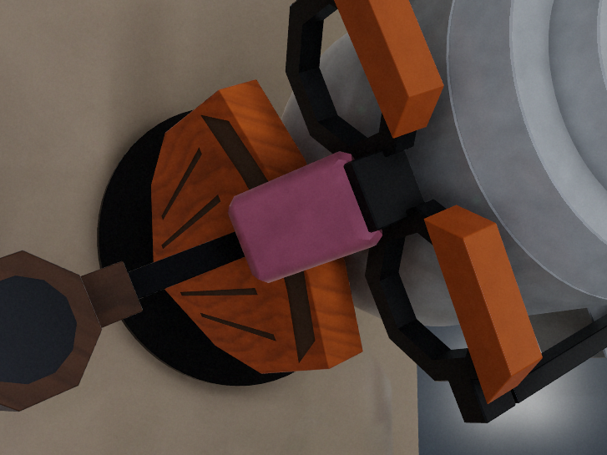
Prompt: Which would the camera see as farther away: pixel column 323, row 398 or pixel column 289, row 39?
Response: pixel column 323, row 398

Prompt: Which of these is closer to the viewer: pixel column 268, row 336 or the pipe located at column 18, row 345?
Response: pipe located at column 18, row 345

Prompt: Find the distance between the glasses located at column 368, row 212 and the pipe located at column 18, row 345. In centimeters, please. Leave out the unit.
Response: 6.2

Prompt: distance camera pixel column 392, row 117
In centimeters, please. Leave out the unit.
Response: 14.4

Prompt: depth from camera for the glasses located at column 368, row 212
In centimeters, please. Leave out the unit.
Response: 15.2

